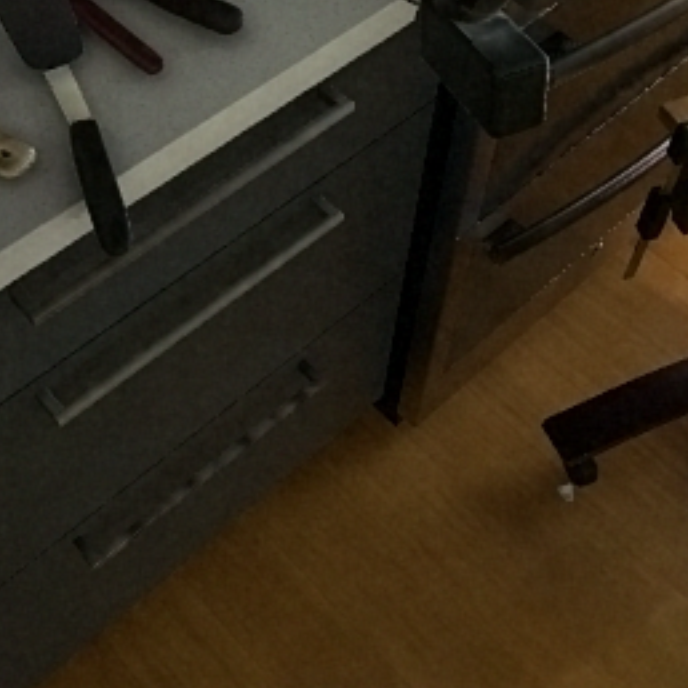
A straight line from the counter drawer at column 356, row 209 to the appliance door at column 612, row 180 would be 0.40m long.
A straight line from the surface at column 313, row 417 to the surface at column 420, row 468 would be 0.25m long.
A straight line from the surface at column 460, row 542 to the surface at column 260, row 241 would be 0.72m long.
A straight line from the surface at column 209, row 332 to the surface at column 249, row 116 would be 0.31m long.
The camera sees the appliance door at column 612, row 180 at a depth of 1.49m.
